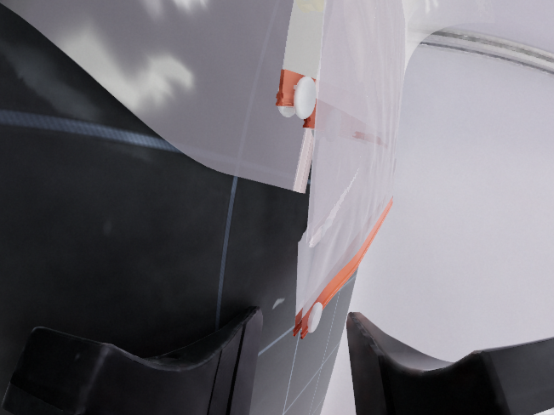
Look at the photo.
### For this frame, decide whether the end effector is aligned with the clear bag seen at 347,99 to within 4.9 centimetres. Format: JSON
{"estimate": false}

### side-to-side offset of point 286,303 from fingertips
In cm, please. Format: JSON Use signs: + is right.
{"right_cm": -1.4}

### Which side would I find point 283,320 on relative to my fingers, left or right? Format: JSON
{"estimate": "left"}

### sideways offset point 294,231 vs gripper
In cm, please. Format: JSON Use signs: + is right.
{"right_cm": -0.7}

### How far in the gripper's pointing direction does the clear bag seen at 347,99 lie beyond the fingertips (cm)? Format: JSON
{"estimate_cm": 4.9}

